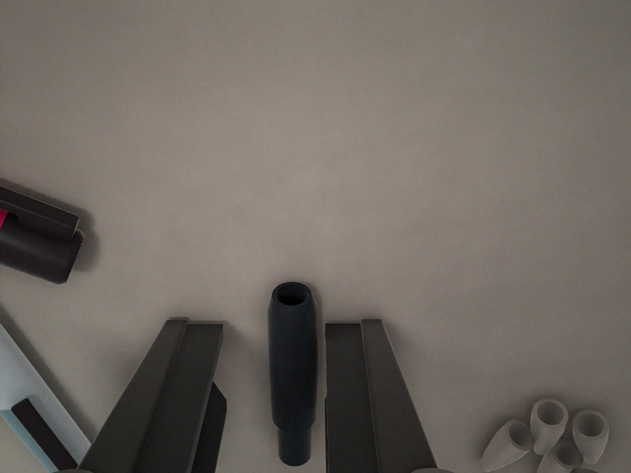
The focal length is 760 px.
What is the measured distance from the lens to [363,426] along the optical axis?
12.4 cm

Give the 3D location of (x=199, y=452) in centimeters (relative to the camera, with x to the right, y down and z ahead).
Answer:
(-2.2, 4.1, 14.2)

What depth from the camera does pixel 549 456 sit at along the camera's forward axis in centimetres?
18.2

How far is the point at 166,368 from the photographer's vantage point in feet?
0.461

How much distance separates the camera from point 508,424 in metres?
0.178

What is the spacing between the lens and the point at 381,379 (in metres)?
0.136

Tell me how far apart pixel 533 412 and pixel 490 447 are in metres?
0.016

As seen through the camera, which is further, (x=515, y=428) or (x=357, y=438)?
(x=515, y=428)

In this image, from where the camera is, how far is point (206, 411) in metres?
0.154

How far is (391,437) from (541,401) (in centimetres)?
6.8

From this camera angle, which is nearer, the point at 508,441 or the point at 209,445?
the point at 209,445

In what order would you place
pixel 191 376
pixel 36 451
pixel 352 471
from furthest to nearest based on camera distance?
pixel 36 451 > pixel 191 376 > pixel 352 471

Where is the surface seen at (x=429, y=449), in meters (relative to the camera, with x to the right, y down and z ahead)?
(0.018, 0.033, 0.117)

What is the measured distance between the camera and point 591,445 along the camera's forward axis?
0.571 ft

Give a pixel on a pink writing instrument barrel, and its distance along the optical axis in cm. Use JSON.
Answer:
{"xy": [39, 232], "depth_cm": 13.7}

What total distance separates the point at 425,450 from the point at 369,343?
3.5cm

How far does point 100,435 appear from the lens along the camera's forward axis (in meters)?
0.121

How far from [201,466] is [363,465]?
0.126 ft
